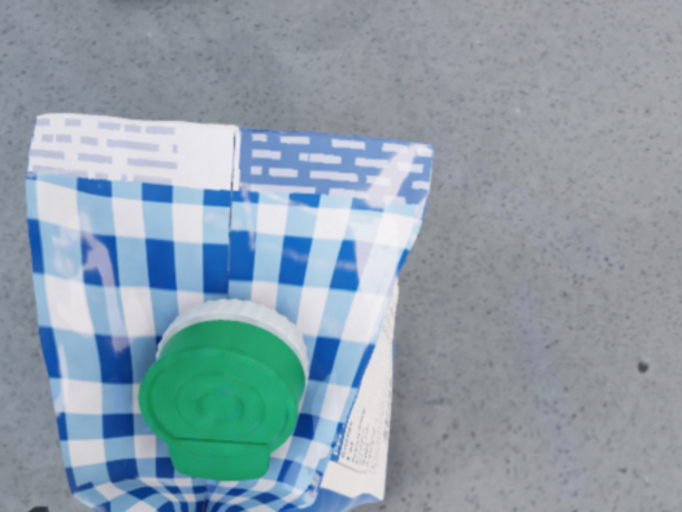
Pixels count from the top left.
Q1. how far away is point [196, 85] from point [357, 108]
a. 0.074 m b. 0.145 m
A1. a

Q2. how far away is point [99, 295] from point [365, 51]
a. 0.431 m b. 0.251 m
A2. b

Q3. how far away is point [516, 460] from point [274, 186]
a. 0.307 m b. 0.219 m
A3. b

Q4. How far back from the lens is point [516, 460]?
a. 0.320 m b. 0.669 m
A4. a

Q5. Which of point [16, 482] and point [99, 295] is the camera farther from?
a. point [16, 482] b. point [99, 295]
A5. a

Q6. Quick one: depth of point [357, 108]?
a. 2.199 m b. 0.364 m c. 0.663 m d. 1.207 m
A6. b

Q7. Looking at this photo, what's the depth of point [365, 51]?
a. 0.078 m b. 0.036 m c. 0.170 m d. 0.371 m
A7. d

Q8. Need the closer of point [196, 85] and point [274, 186] to the camera.
a. point [274, 186] b. point [196, 85]
A8. a

